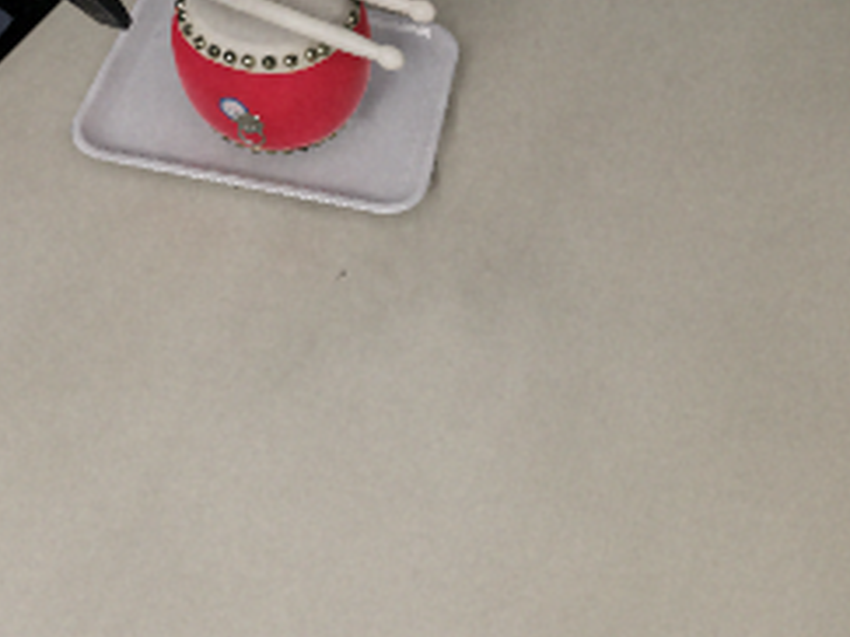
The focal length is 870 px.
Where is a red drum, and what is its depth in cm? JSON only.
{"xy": [215, 47], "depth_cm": 55.6}
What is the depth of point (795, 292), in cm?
63.3
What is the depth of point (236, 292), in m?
0.584
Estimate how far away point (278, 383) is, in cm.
55.3
